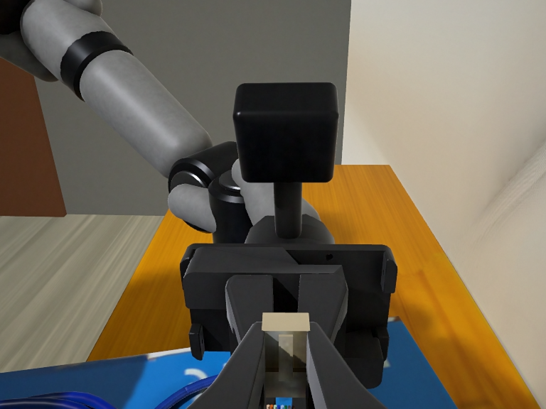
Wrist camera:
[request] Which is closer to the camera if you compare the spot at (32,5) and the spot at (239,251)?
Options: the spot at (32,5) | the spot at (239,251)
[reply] the spot at (239,251)
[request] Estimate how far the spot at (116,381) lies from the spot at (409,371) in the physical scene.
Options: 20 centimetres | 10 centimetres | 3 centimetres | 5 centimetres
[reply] 20 centimetres
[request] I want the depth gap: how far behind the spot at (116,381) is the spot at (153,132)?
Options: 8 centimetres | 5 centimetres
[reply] 5 centimetres
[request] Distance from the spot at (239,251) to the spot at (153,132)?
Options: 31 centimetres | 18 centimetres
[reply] 18 centimetres
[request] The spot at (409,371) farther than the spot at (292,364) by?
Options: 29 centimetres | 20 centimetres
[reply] 20 centimetres
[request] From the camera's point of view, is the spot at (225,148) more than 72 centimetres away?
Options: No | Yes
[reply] No
